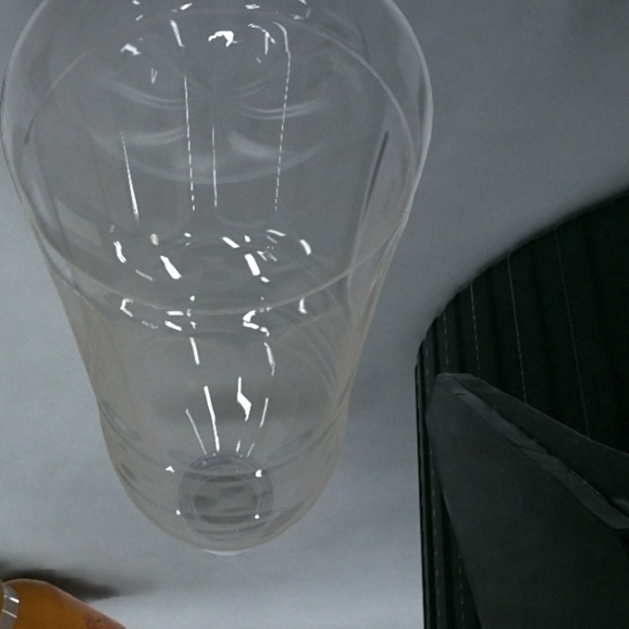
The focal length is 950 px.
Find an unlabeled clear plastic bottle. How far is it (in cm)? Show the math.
Pixel: (218, 380)
Endpoints: (43, 263), (390, 263)
Span in the image = 390 - 43 = 347 px
Real span ≈ 5.1 cm
Depth = focal length · real span / span in the image = 950 · 5.1 / 347 = 14.0 cm
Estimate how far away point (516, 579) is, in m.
0.117
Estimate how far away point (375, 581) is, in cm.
54.7
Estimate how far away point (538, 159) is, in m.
0.199
